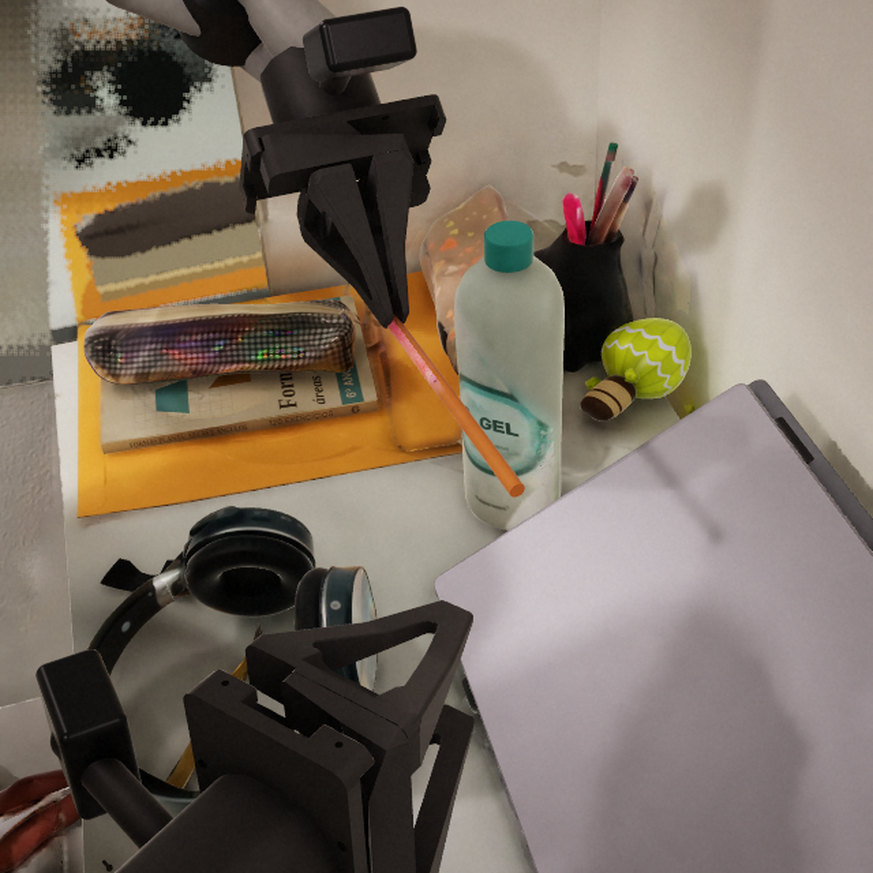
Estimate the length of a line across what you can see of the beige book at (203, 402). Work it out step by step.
Actual size: about 20.4 cm
Endpoints: (101, 426), (369, 365)
Apparent size = sqrt((369 - 101)^2 + (426 - 365)^2) = 275 px
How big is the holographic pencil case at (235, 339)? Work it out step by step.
Actual size: about 20.4 cm
Endpoints: (83, 349), (355, 332)
Apparent size = sqrt((355 - 83)^2 + (349 - 332)^2) = 273 px
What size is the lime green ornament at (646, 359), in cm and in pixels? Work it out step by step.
Actual size: about 8.1 cm
Endpoints: (586, 385), (689, 341)
Apparent size = sqrt((689 - 586)^2 + (385 - 341)^2) = 112 px
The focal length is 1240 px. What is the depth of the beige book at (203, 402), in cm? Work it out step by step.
Distance = focal length * actual size / apparent size = 1240 * 20.4 / 275 = 92.0 cm
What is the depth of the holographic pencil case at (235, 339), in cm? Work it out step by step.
Distance = focal length * actual size / apparent size = 1240 * 20.4 / 273 = 92.7 cm
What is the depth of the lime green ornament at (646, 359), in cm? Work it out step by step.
Distance = focal length * actual size / apparent size = 1240 * 8.1 / 112 = 89.7 cm
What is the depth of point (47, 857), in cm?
115.3
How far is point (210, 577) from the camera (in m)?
0.736
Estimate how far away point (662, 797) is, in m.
0.615
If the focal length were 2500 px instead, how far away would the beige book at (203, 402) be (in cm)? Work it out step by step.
Distance = focal length * actual size / apparent size = 2500 * 20.4 / 275 = 185.5 cm
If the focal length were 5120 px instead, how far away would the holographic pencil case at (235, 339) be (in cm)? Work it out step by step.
Distance = focal length * actual size / apparent size = 5120 * 20.4 / 273 = 382.6 cm
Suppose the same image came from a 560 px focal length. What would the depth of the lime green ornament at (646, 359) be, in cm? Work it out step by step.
Distance = focal length * actual size / apparent size = 560 * 8.1 / 112 = 40.5 cm
